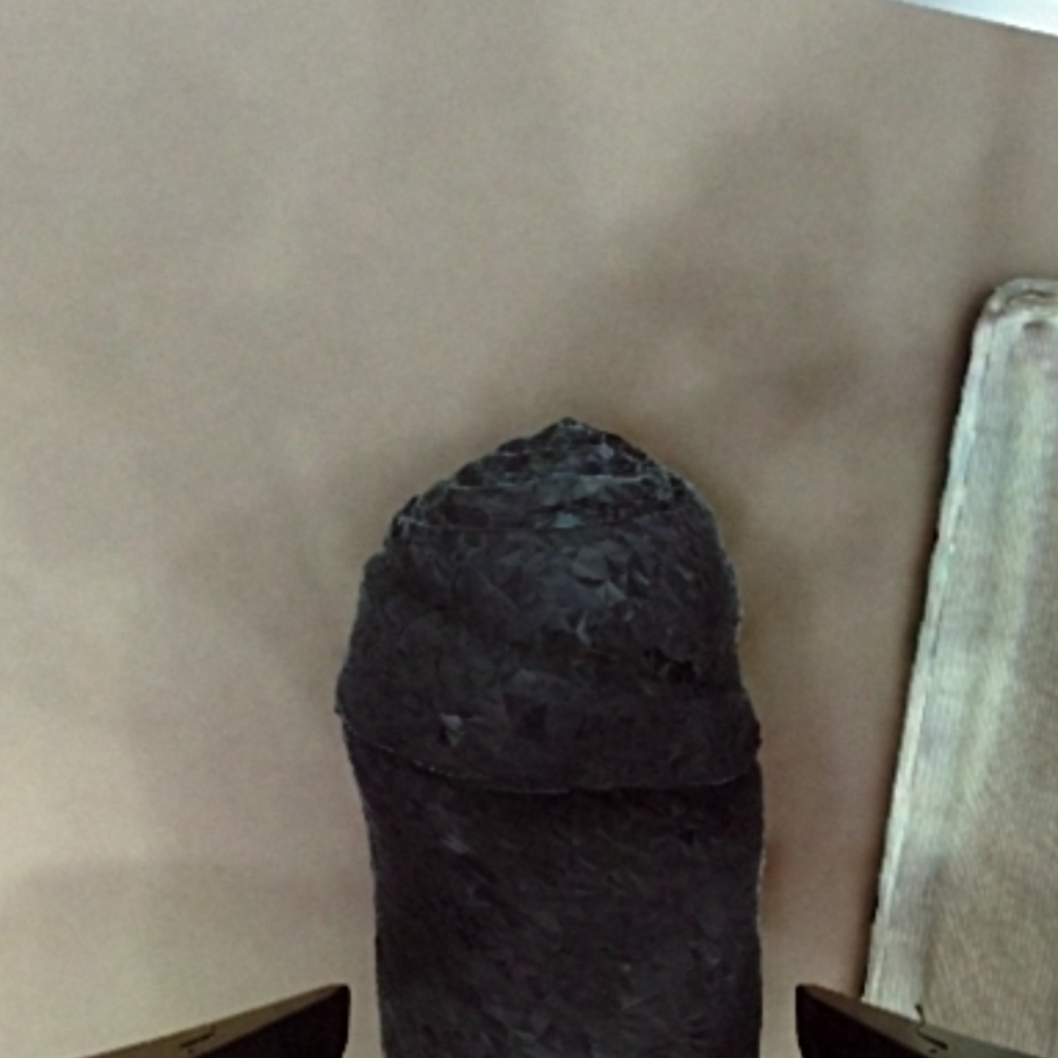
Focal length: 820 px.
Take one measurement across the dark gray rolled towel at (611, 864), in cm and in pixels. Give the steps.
Actual size: about 7.2 cm
Endpoints: (373, 879), (761, 856)
Size in pixels = sqrt((761 - 373)^2 + (879 - 856)^2) = 389 px
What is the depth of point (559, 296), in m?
0.188
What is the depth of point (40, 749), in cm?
18.1
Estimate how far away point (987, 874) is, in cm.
20.3
